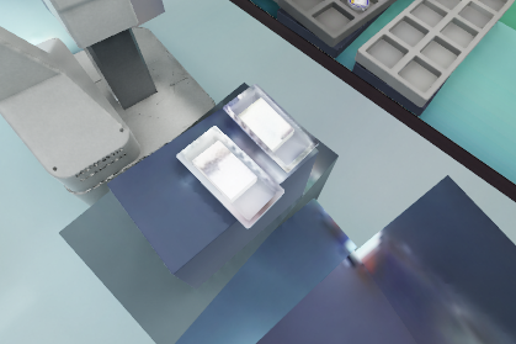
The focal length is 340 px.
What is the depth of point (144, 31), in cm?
129.0
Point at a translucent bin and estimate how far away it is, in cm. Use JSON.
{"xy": [265, 196], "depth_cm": 60.5}
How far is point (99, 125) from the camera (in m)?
0.921
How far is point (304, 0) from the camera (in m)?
0.678
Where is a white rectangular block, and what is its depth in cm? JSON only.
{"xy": [232, 170], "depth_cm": 60.0}
